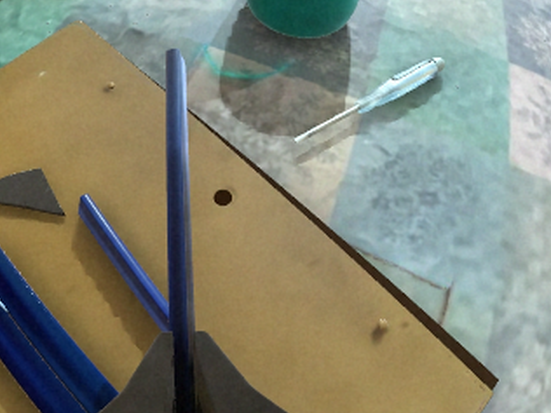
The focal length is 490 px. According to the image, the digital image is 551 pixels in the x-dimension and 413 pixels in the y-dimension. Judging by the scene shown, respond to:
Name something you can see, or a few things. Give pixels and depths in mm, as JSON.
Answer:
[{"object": "dark blue bar", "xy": [39, 382], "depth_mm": 158}]

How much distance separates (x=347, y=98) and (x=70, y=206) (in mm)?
166

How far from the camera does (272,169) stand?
252mm

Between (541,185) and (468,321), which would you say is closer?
(468,321)

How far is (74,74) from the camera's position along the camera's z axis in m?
0.238

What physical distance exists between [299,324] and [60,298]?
0.097 meters

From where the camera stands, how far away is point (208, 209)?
0.212 meters

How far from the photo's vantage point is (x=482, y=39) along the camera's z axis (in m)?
0.331

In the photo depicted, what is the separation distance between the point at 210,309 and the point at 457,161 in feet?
0.549

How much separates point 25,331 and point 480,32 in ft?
1.144

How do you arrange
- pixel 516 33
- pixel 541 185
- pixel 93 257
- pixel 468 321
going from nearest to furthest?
1. pixel 93 257
2. pixel 468 321
3. pixel 541 185
4. pixel 516 33

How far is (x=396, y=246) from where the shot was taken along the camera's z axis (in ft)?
0.793

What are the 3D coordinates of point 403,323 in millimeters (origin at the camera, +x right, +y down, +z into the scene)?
(55, 49, 200)

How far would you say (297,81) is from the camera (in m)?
0.283

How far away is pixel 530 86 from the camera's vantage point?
31.5 cm

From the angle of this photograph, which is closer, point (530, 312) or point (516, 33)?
point (530, 312)

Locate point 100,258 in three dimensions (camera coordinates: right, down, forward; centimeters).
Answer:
(-7.2, 2.2, 19.5)

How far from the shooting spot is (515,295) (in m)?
0.238
